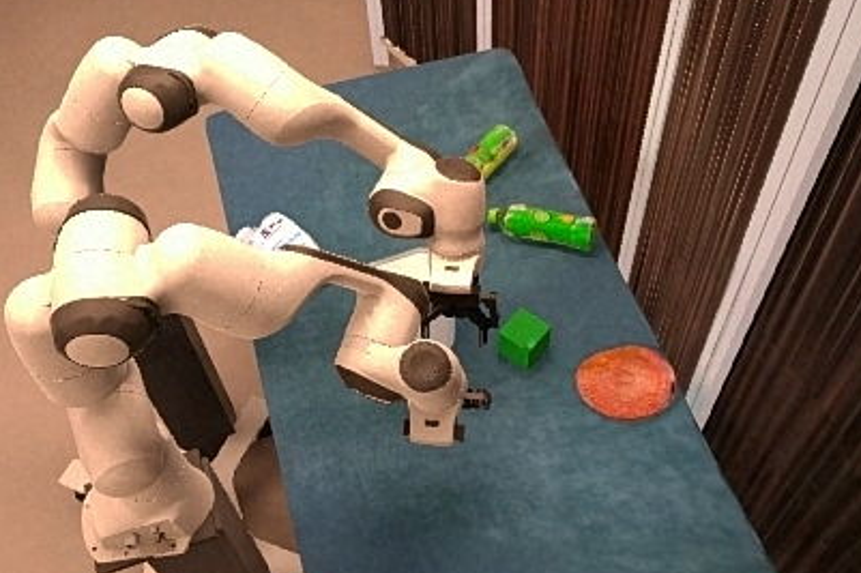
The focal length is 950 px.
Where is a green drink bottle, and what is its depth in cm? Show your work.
Pixel: (529, 222)
Endpoints: (496, 216), (594, 235)
Apparent size = √((594 − 496)² + (235 − 216)²) = 100 px
True size ≈ 20.2 cm
Distance = focal length × true size ÷ apparent size = 950 × 20.2 ÷ 100 = 191.9 cm
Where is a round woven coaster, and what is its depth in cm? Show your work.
Pixel: (628, 383)
Endpoints: (578, 384), (676, 384)
Apparent size = 676 − 578 = 98 px
True size ≈ 17.9 cm
Distance = focal length × true size ÷ apparent size = 950 × 17.9 ÷ 98 = 173.5 cm
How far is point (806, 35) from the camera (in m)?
1.248
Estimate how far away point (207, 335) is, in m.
2.694
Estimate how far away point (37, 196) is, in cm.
155.1
